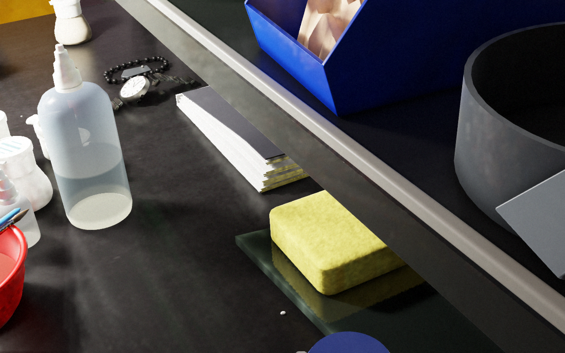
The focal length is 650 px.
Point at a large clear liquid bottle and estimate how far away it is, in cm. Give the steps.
Pixel: (89, 206)
Endpoints: (51, 163), (120, 148)
Apparent span = sqrt((120 - 51)**2 + (163 - 148)**2) = 71 px
Actual span ~ 5.6 cm
Depth = focal length * actual span / apparent span = 650 * 5.6 / 71 = 51.3 cm
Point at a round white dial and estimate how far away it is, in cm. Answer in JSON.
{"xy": [129, 92], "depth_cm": 74.6}
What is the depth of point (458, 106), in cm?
33.8
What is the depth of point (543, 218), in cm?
22.1
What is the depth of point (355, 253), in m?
0.461
